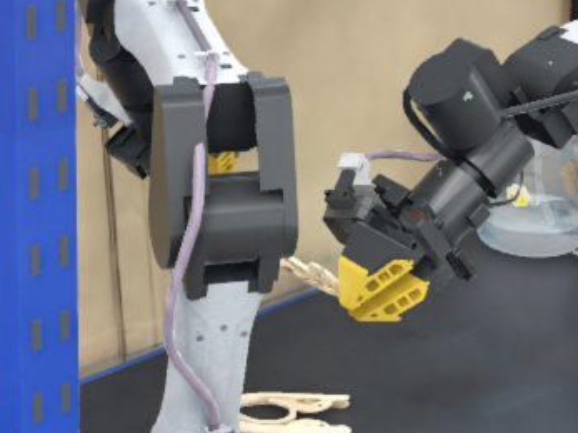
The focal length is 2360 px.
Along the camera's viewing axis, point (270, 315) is 2.35 m out.
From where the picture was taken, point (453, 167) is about 1.92 m away.
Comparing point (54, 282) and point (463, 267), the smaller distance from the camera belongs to point (54, 282).
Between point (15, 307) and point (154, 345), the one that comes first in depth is point (15, 307).
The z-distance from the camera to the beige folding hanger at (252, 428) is 2.10 m.
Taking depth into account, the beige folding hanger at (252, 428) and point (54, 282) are 0.69 m apart.
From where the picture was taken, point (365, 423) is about 2.14 m away.
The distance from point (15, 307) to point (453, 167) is 0.58 m.
